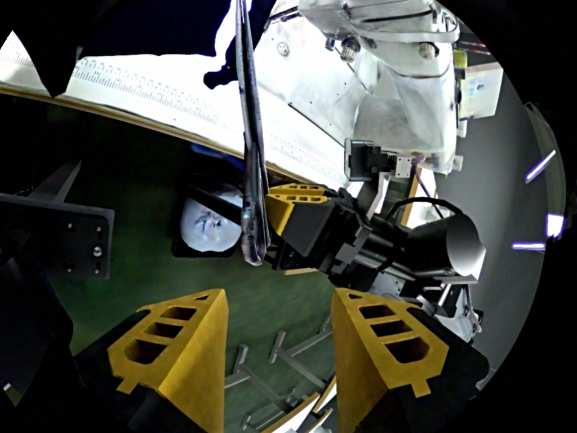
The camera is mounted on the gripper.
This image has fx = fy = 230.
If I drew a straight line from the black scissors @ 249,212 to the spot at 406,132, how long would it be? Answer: 41.0 centimetres
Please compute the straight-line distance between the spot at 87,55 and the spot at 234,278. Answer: 145.8 centimetres
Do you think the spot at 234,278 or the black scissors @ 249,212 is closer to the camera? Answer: The black scissors @ 249,212
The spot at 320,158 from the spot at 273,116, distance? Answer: 15.4 centimetres
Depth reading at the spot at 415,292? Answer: 23.6 centimetres
